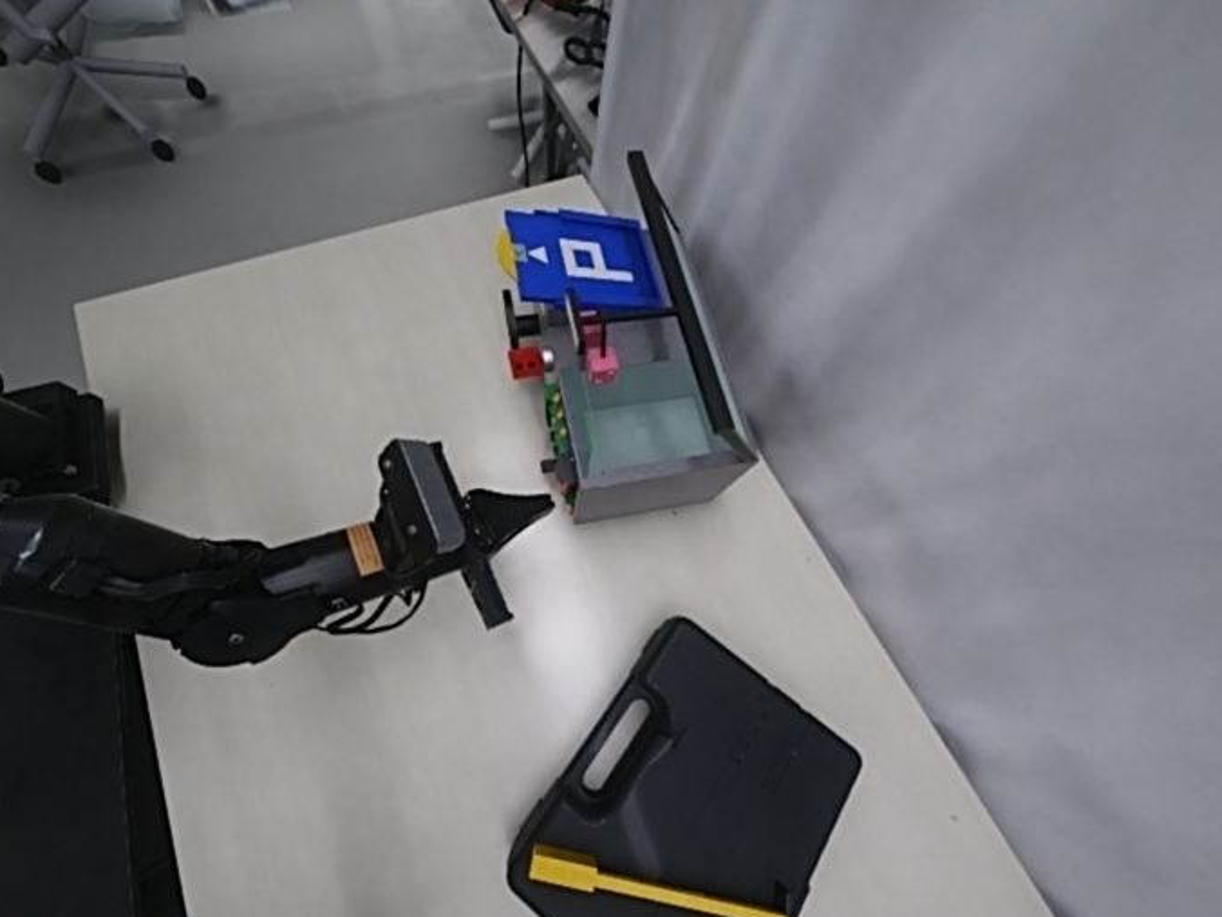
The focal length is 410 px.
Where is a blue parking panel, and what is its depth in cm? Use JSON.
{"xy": [552, 268], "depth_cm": 39.1}
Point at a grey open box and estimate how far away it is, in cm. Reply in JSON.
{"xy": [687, 391], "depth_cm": 39.6}
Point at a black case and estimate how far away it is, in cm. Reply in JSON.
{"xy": [734, 762], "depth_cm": 36.3}
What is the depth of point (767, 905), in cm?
33.3
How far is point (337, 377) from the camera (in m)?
0.507
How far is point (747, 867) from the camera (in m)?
0.340
